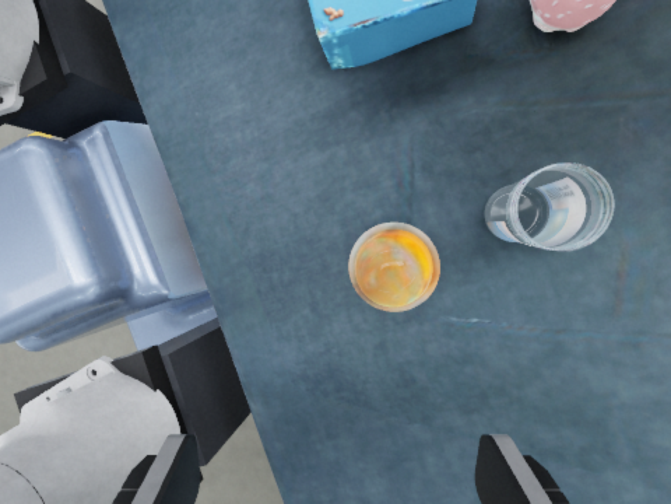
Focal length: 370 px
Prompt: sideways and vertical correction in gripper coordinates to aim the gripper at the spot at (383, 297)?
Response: right by 1.9 inches, down by 1.6 inches

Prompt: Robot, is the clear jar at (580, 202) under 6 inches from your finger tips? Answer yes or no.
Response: no

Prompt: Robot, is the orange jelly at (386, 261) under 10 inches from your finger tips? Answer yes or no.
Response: yes

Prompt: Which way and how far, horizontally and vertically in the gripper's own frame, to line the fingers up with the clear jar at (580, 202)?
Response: right by 7.0 inches, up by 2.0 inches

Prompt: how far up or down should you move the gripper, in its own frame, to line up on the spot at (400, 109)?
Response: up by 4.8 inches

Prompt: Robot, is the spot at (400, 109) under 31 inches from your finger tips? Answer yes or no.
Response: yes

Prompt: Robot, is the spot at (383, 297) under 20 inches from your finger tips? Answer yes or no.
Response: yes

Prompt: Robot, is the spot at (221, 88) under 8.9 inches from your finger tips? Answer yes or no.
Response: no

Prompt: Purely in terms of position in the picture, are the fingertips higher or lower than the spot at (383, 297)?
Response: lower

